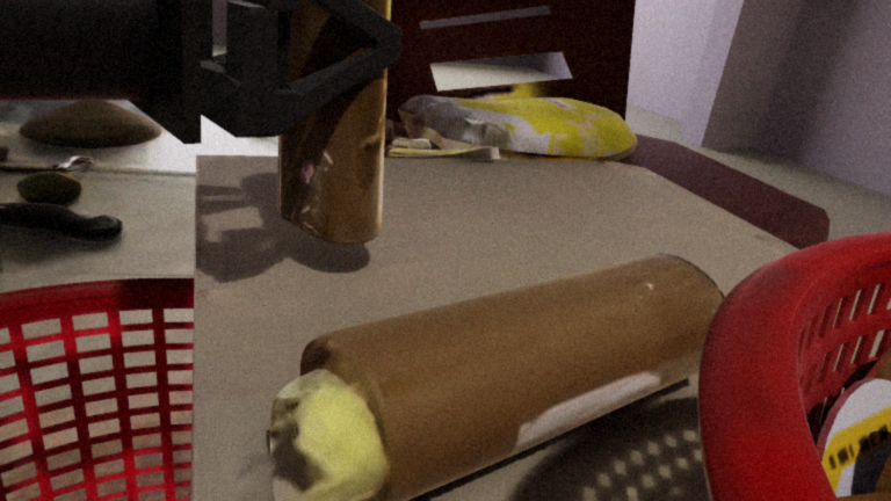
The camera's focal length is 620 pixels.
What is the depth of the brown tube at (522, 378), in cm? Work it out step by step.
Real size ~ 5.2 cm
Edge pixels: (501, 292), (538, 444)
Apparent size = sqrt((538 - 501)**2 + (444 - 292)**2) = 156 px
Depth = focal length * real size / apparent size = 620 * 5.2 / 156 = 20.7 cm
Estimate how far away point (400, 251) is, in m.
0.359
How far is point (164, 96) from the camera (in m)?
0.222
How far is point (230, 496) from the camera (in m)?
0.185
